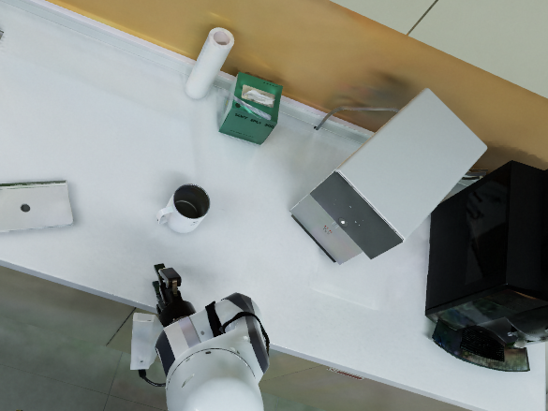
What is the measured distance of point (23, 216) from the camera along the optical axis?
116.7 cm

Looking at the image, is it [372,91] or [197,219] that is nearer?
[197,219]

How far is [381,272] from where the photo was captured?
1.47 m

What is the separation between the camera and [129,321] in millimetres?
1447

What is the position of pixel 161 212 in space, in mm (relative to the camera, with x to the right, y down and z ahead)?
(-239, 14, 1224)

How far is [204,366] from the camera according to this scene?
0.65 meters

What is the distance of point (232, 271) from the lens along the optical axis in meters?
1.32

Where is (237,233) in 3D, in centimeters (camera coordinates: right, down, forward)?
(-8.6, 6.6, 136.1)

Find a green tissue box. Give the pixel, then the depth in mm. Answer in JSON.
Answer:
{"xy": [244, 111], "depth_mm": 1355}

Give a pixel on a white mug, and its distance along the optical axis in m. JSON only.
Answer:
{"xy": [189, 208], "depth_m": 1.326}

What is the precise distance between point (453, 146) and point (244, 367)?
706 mm

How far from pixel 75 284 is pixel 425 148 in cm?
75.9

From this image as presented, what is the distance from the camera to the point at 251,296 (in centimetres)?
131.7

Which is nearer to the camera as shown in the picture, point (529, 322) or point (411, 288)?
point (529, 322)

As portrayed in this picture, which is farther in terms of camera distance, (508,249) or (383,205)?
(508,249)

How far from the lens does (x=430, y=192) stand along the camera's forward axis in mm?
1110

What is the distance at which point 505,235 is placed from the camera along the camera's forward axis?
126.6cm

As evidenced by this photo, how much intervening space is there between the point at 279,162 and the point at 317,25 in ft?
1.17

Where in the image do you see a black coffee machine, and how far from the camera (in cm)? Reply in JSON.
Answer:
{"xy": [544, 254], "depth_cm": 125.1}

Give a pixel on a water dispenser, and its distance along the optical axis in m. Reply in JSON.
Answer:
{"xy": [399, 172], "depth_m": 1.102}

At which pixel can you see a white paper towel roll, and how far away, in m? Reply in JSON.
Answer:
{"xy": [200, 75], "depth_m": 1.365}

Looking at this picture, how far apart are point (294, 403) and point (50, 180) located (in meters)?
1.32
